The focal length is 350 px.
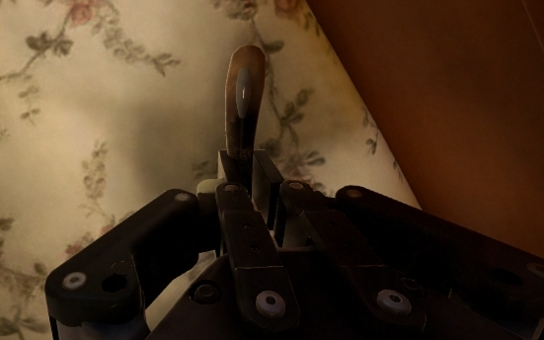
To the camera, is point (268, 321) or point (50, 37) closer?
point (268, 321)

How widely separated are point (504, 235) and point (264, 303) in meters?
0.174

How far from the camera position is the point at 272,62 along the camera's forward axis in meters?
0.191

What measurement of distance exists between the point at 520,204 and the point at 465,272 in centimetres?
8.8

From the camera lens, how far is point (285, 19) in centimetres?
18.9

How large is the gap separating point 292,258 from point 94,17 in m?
0.143

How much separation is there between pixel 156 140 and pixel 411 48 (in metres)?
0.122

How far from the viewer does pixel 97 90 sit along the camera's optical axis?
157 mm

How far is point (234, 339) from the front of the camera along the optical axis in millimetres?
74

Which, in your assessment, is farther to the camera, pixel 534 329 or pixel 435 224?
pixel 435 224

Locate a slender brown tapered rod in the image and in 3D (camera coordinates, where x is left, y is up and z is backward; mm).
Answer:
(251, 82), at (10, 36, -146)

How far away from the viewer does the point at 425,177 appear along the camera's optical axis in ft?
0.799

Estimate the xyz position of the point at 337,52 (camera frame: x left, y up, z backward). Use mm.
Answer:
(-36, 73, -230)

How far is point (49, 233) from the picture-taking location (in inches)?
6.86

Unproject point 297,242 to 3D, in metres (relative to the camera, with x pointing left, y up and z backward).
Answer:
(-0.006, -0.022, -0.117)

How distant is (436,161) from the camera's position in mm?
217

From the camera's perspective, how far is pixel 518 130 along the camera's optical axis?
0.489 ft

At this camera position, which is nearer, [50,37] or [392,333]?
[392,333]
